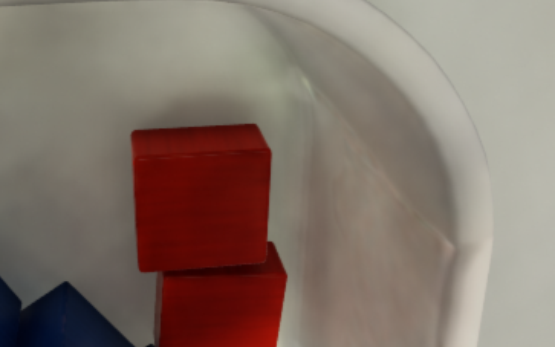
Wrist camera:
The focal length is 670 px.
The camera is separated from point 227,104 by 16 cm.
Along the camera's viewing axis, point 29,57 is 15 cm out.
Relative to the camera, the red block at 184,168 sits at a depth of 15 cm.
